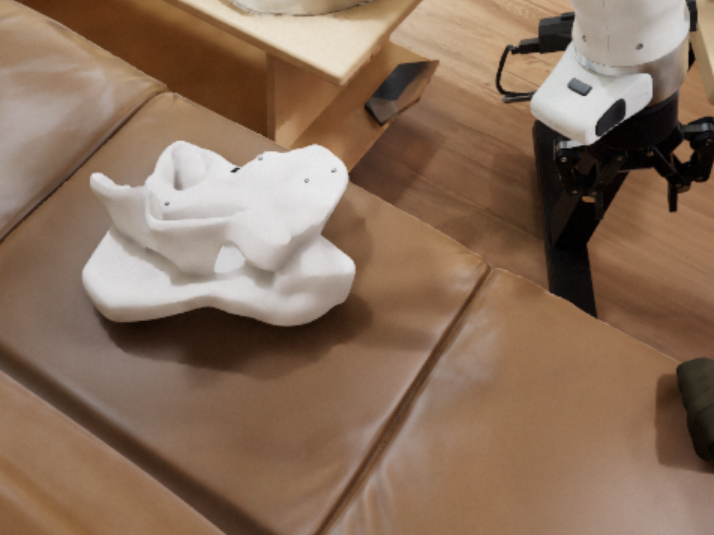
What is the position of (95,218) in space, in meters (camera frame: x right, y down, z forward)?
(-0.365, -0.069, 1.105)

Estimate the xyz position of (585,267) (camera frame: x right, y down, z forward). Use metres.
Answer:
(0.448, 0.001, 1.572)

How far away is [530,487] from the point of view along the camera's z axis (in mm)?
927

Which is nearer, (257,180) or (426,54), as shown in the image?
(257,180)

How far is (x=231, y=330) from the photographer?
101.6 centimetres

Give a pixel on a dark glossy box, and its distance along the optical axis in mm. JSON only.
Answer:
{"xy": [401, 98], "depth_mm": 1719}

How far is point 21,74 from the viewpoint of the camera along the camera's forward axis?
1.219 metres

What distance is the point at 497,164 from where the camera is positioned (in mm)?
1826

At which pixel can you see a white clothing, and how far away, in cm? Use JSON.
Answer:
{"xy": [191, 216], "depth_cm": 102.5}

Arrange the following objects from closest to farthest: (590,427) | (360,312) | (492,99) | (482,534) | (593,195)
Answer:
(593,195)
(482,534)
(590,427)
(360,312)
(492,99)

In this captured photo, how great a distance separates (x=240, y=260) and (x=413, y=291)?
9.27 inches

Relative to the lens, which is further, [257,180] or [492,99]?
[492,99]

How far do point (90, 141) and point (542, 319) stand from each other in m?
0.703

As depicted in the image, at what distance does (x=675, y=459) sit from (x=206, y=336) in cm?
59.4

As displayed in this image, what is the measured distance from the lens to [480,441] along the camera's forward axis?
961mm

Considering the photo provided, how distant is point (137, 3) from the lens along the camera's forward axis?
6.055 feet

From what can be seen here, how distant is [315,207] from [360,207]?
12.5 cm

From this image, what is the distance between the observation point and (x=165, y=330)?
3.312ft

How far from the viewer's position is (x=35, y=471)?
0.517 m
